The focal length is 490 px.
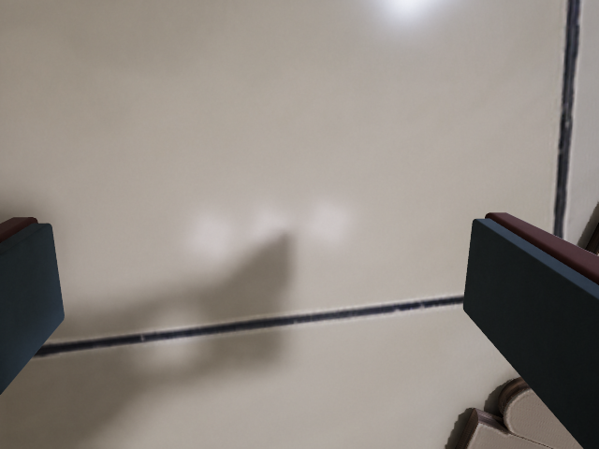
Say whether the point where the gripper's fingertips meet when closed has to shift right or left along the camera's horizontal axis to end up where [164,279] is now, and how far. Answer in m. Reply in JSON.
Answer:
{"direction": "left", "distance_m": 0.045}

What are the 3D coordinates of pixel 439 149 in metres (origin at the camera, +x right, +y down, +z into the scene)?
(0.053, -0.028, 0.184)

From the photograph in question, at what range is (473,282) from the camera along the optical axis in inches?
3.69

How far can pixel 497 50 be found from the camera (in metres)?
0.176

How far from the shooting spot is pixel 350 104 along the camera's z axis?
0.578 feet

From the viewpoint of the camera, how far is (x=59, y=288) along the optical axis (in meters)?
0.091

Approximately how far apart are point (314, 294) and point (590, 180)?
0.388 ft

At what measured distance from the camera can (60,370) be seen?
0.632 feet

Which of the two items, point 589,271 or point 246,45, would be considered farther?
point 246,45

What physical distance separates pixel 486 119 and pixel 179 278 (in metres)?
0.131

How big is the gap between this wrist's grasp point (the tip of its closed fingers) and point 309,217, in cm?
8.0

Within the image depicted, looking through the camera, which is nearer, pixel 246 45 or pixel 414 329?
pixel 246 45

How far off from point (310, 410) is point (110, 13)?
0.170m

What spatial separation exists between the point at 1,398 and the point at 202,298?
9.0cm

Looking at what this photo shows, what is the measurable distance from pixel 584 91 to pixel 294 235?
0.122m

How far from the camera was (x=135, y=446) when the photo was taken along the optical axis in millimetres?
206

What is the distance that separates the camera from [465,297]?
0.097m

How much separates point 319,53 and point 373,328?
0.110m

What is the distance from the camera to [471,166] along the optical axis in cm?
18.7

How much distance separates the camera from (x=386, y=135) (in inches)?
7.11

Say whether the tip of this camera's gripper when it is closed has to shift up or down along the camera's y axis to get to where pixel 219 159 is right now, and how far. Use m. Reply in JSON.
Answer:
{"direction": "up", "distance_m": 0.028}

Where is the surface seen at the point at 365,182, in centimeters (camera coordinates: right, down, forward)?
(2.5, -1.6, 18.5)

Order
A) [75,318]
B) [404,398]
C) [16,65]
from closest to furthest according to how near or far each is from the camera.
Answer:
1. [16,65]
2. [75,318]
3. [404,398]

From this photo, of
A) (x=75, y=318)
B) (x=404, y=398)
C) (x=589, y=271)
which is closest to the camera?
(x=589, y=271)

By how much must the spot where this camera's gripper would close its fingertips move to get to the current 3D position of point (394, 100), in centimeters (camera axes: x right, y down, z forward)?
(4.1, -5.0, 7.1)

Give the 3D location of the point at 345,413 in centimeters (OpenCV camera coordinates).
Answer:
(2.0, 8.2, 21.2)

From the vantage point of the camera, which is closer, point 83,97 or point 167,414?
point 83,97
